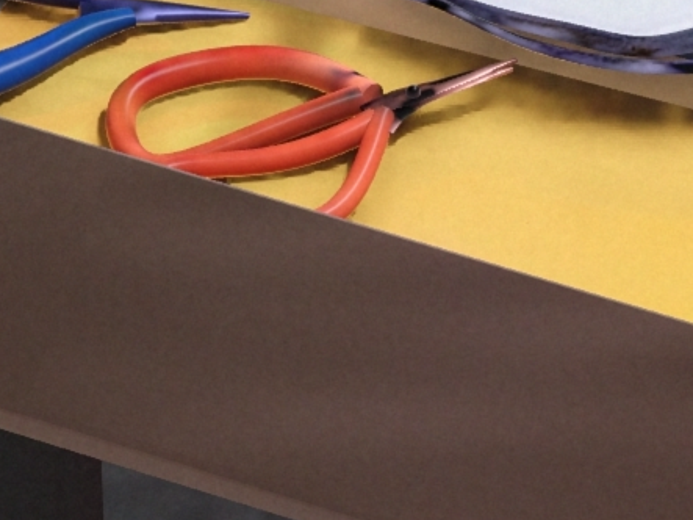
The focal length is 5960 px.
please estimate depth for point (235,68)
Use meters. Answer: 1.8 m.
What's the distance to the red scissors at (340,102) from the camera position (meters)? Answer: 1.7 m.
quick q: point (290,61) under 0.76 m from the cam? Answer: No.
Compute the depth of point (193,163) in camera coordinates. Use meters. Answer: 1.7 m.
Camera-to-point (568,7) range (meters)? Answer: 1.8 m.
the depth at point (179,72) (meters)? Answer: 1.7 m.
